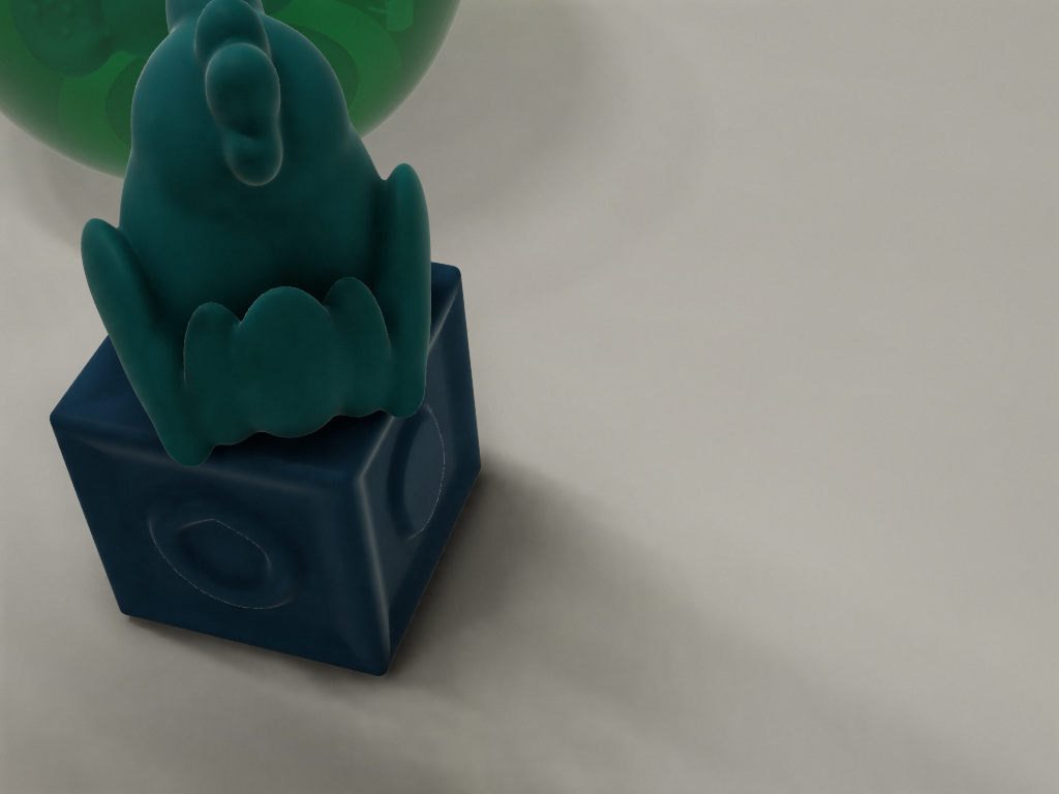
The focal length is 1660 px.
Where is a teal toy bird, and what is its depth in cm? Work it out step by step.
Position in the image: (235, 295)
Opposite edges: (81, 256), (418, 177)
Size in the image = sqrt((418 - 81)^2 + (256 - 177)^2) = 346 px
Actual size ≈ 5.4 cm
Distance from the camera = focal length * actual size / size in the image = 1660 * 5.4 / 346 = 25.9 cm
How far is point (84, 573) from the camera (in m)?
0.321
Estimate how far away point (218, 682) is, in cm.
30.1
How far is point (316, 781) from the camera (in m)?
0.286
